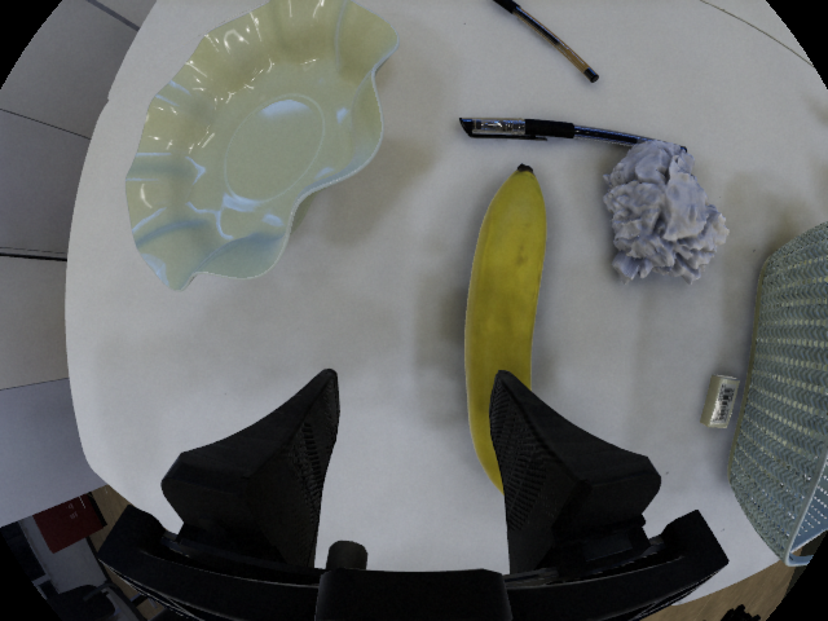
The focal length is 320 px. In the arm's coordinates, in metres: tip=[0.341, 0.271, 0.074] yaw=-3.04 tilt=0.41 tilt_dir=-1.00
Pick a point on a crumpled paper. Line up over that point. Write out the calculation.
Crumpled paper: pixel (650, 224)
Where the gripper would land: (435, 363)
Offset right in the image ≈ 0.112 m
Offset up in the image ≈ 0.075 m
Image right, in the arm's axes = (cos(yaw), sin(yaw)) = (cos(-3.04), sin(-3.04)) = (-0.995, -0.101)
Image up, in the arm's axes = (-sin(yaw), cos(yaw)) = (0.101, -0.995)
Move = offset right × image right + offset up × image up = 0.112 × (-0.995, -0.101) + 0.075 × (0.101, -0.995) = (-0.104, -0.086) m
New position = tip + move = (0.341, 0.271) + (-0.104, -0.086) = (0.237, 0.185) m
Distance to move = √((-0.104)² + (-0.086)²) = 0.135 m
Lined up to begin with (within 0.02 m)? 0.135 ≥ 0.02, so no
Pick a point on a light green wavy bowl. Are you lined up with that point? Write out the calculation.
Light green wavy bowl: pixel (192, 190)
Where the gripper would land: (435, 363)
Offset right in the image ≈ -0.188 m
Offset up in the image ≈ 0.121 m
Image right, in the arm's axes = (cos(yaw), sin(yaw)) = (cos(-3.04), sin(-3.04)) = (-0.995, -0.101)
Image up, in the arm's axes = (-sin(yaw), cos(yaw)) = (0.101, -0.995)
Move = offset right × image right + offset up × image up = -0.188 × (-0.995, -0.101) + 0.121 × (0.101, -0.995) = (0.199, -0.101) m
New position = tip + move = (0.341, 0.271) + (0.199, -0.101) = (0.540, 0.170) m
Distance to move = √(0.199² + (-0.101)²) = 0.223 m
Lined up (within 0.02 m)? 0.223 ≥ 0.02, so no
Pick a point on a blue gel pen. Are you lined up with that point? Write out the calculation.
Blue gel pen: pixel (616, 137)
Where the gripper would land: (435, 363)
Offset right in the image ≈ 0.110 m
Offset up in the image ≈ 0.134 m
Image right, in the arm's axes = (cos(yaw), sin(yaw)) = (cos(-3.04), sin(-3.04)) = (-0.995, -0.101)
Image up, in the arm's axes = (-sin(yaw), cos(yaw)) = (0.101, -0.995)
Move = offset right × image right + offset up × image up = 0.110 × (-0.995, -0.101) + 0.134 × (0.101, -0.995) = (-0.096, -0.144) m
New position = tip + move = (0.341, 0.271) + (-0.096, -0.144) = (0.245, 0.127) m
Distance to move = √((-0.096)² + (-0.144)²) = 0.173 m
Lined up (within 0.02 m)? 0.173 ≥ 0.02, so no
